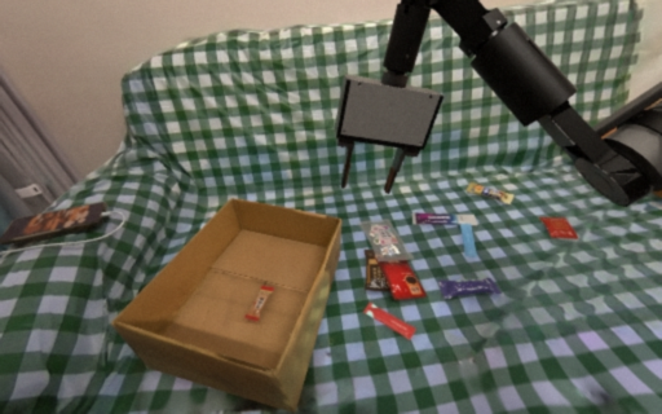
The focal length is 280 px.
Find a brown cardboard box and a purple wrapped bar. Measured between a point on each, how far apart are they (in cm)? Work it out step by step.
Brown cardboard box: at (246, 245), depth ≈ 65.2 cm
Purple wrapped bar: at (449, 291), depth ≈ 54.1 cm
Difference in the image plane ≈ 43.4 cm
Depth difference = 65.2 − 54.1 = 11.1 cm
Straight-line distance = √(difference in the image plane² + depth difference²) = √(43.4² + 11.1²) = 44.8 cm
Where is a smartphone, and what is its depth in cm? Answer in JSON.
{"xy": [64, 219], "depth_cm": 55.6}
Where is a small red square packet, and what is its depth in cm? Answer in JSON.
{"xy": [556, 225], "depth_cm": 65.3}
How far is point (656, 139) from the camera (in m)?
0.295
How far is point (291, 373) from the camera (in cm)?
38.6
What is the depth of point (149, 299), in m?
0.457
